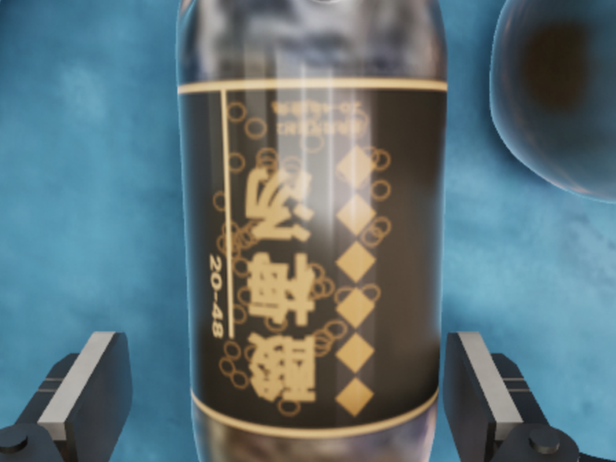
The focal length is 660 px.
How far into the scene is pixel (282, 417), counting from the camera? 0.129 meters.
How far away does pixel (542, 145) sit from the point where this was shot? 0.141 meters.
Can you tell how far pixel (343, 447) is from the camera? 0.130 meters.
How far is pixel (200, 340) from where the picture was taken? 0.140 meters.
I'd like the distance from the camera to pixel (209, 422). 0.140 meters.
